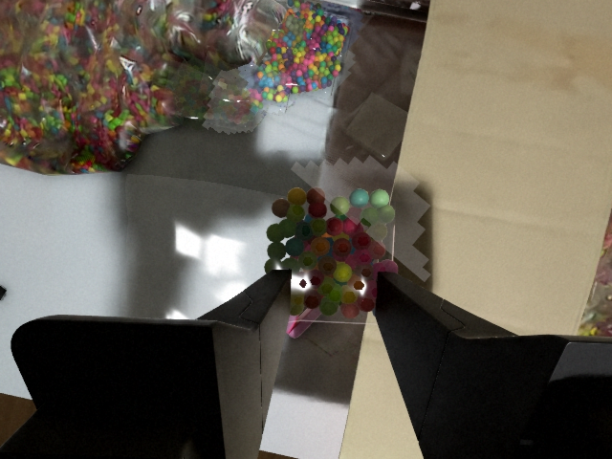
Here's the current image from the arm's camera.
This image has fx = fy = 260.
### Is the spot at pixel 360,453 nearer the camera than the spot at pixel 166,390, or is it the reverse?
spot at pixel 166,390

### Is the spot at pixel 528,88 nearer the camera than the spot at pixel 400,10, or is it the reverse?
spot at pixel 528,88

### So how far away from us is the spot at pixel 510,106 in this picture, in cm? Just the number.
15.5

